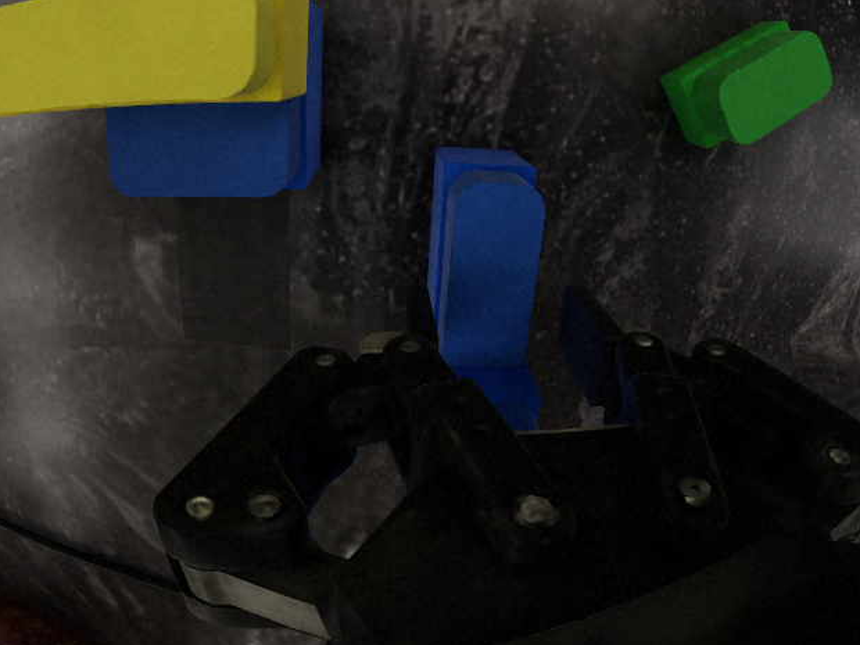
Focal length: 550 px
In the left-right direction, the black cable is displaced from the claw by 237 millimeters to the left.
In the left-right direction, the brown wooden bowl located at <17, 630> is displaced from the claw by 305 millimeters to the left.
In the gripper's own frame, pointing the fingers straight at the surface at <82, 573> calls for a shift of 259 millimeters to the left and 246 millimeters down.
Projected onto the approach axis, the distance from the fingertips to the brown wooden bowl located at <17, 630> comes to 6 millimeters.
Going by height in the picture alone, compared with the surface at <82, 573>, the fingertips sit higher.
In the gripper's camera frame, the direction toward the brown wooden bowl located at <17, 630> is down.
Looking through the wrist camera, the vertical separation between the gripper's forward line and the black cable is 215 millimeters down.
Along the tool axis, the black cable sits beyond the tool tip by 53 millimeters.
